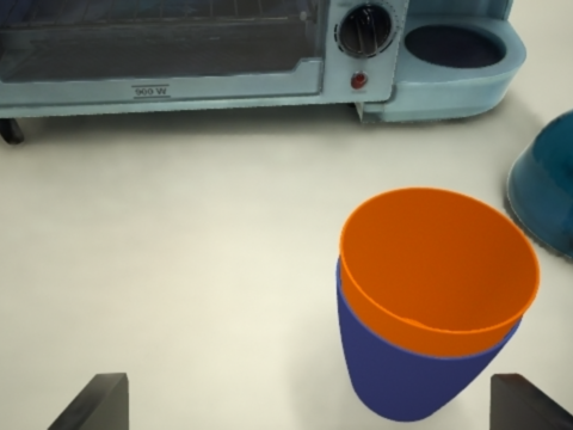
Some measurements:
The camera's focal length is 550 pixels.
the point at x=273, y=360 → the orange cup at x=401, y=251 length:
9.0cm
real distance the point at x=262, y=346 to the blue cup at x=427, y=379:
10.7cm
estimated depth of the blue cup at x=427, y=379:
21.7cm
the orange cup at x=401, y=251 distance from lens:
26.8cm
